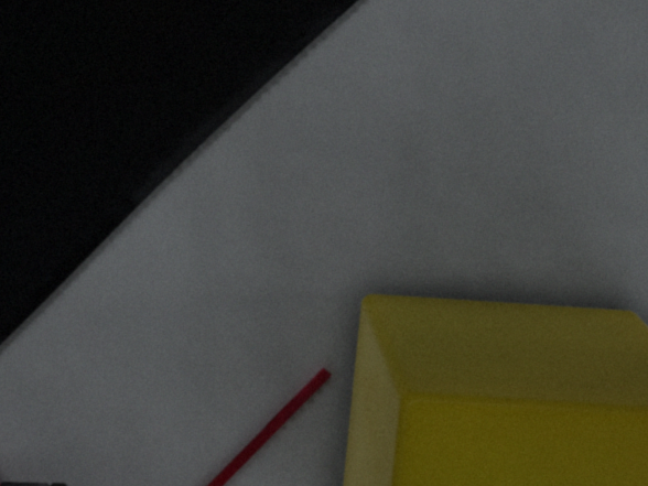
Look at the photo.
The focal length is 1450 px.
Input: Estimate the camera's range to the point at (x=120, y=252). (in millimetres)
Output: 252 mm
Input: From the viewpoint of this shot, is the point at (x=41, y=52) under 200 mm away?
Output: no
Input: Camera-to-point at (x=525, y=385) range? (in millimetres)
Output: 219 mm
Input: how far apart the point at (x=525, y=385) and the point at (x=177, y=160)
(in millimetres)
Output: 70 mm
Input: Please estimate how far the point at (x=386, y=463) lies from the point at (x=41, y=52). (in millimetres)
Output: 88 mm
